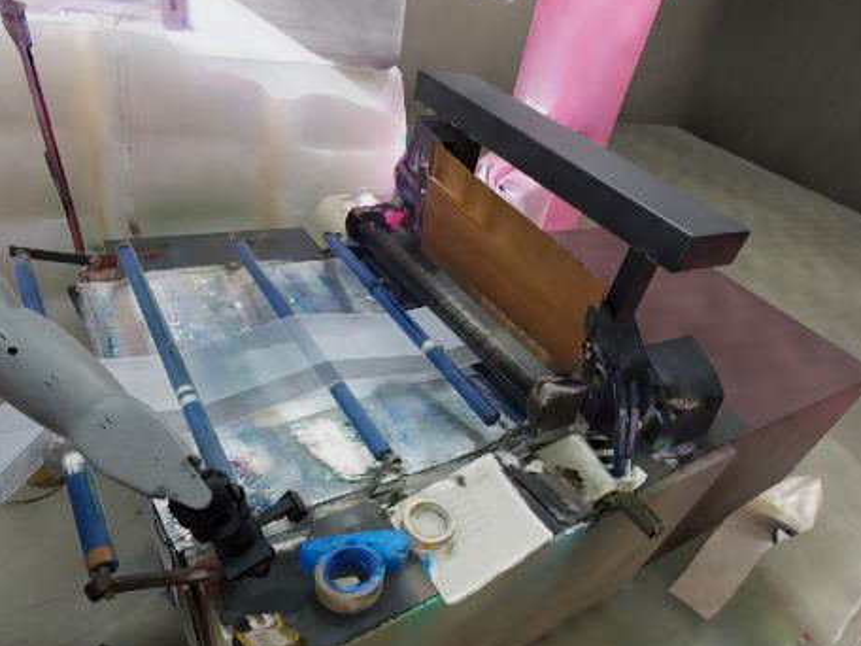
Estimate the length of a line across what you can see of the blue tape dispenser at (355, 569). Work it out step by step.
True size ≈ 11.7 cm
Edges: (350, 534), (361, 609)
Size in pixels = sqrt((361 - 350)^2 + (609 - 534)^2) = 76 px
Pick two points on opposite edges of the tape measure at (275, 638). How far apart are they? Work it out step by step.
True size ≈ 9.9 cm
Edges: (232, 645), (303, 635)
Size in pixels = sqrt((303 - 232)^2 + (645 - 635)^2) = 72 px
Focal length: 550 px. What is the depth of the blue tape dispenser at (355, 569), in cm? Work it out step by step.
Depth = focal length * true size / size in pixels = 550 * 11.7 / 76 = 84.7 cm
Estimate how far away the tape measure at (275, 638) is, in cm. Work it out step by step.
Depth = focal length * true size / size in pixels = 550 * 9.9 / 72 = 75.6 cm
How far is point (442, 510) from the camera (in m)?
1.01
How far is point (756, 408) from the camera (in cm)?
167.4
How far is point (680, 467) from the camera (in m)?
1.30
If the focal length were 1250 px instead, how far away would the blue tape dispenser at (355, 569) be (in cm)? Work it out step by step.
Depth = focal length * true size / size in pixels = 1250 * 11.7 / 76 = 192.4 cm
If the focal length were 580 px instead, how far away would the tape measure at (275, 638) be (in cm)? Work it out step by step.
Depth = focal length * true size / size in pixels = 580 * 9.9 / 72 = 79.8 cm
